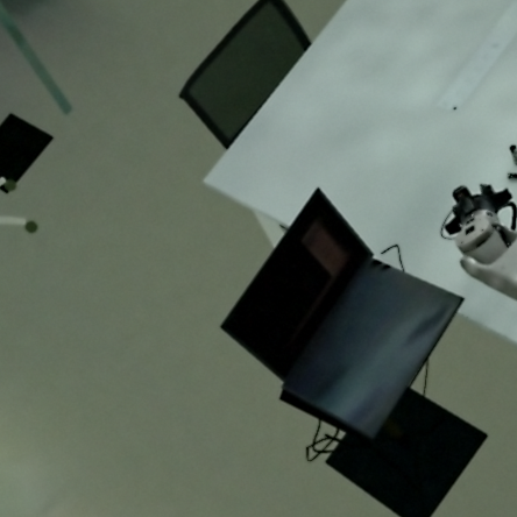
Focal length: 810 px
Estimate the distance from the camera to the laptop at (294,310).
Roughly 171 centimetres.
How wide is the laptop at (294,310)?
Around 39 centimetres across.
